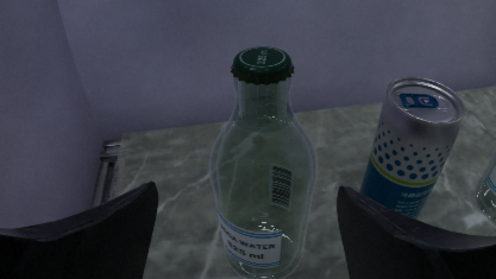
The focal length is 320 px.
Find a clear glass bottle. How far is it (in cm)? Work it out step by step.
Pixel: (253, 240)
Endpoints: (215, 198), (312, 198)
Size in the image = 312 − 215 = 97 px
Physical size ≈ 5.4 cm
Depth = focal length × physical size / size in the image = 320 × 5.4 / 97 = 17.8 cm
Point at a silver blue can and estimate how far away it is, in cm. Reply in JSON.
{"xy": [415, 102], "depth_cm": 17.9}
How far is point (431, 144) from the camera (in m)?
0.166
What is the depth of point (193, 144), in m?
0.350
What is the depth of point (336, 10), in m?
0.328
